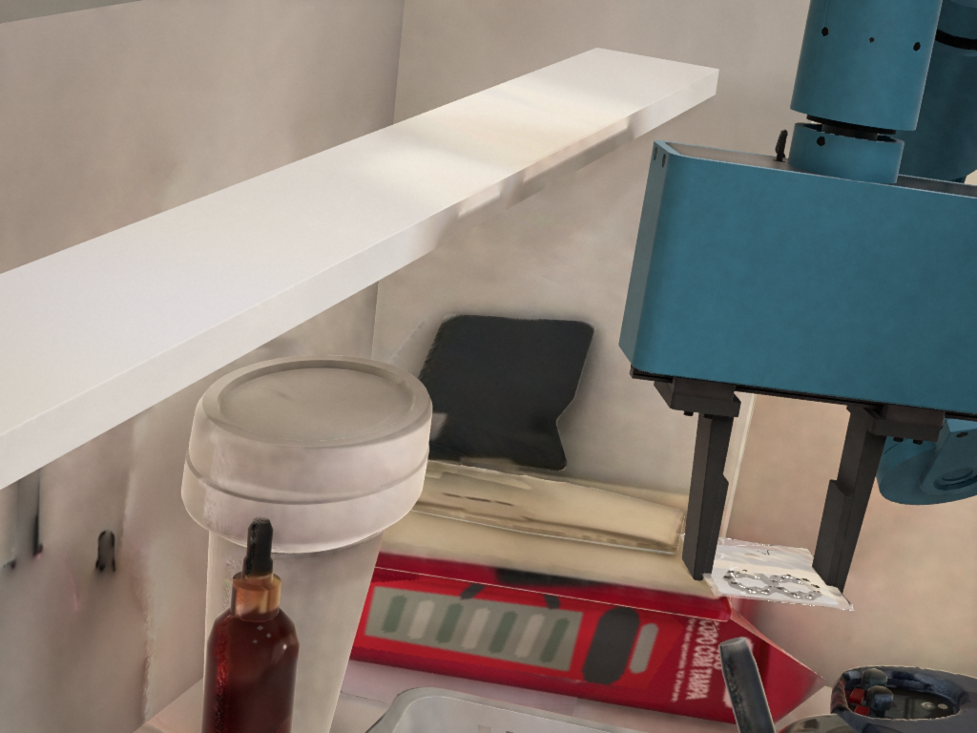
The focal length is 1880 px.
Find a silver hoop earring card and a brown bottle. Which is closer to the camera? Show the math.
Silver hoop earring card: pixel (741, 563), depth: about 76.2 cm
Brown bottle: pixel (243, 677), depth: about 88.1 cm
Compare the depths: 76.2 < 88.1
Closer to the camera: silver hoop earring card
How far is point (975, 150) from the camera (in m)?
0.825
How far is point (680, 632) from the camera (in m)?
1.088
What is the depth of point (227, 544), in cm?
96.7
